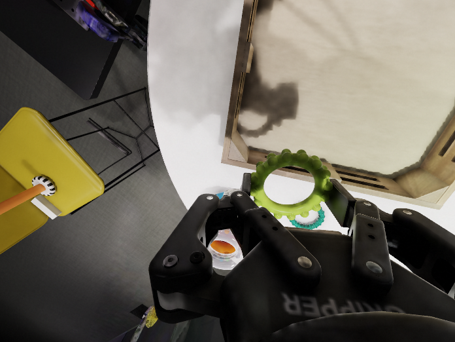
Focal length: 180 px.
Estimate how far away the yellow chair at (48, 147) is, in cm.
75.4
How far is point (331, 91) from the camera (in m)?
0.25
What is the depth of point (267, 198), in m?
0.16
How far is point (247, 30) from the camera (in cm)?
19.7
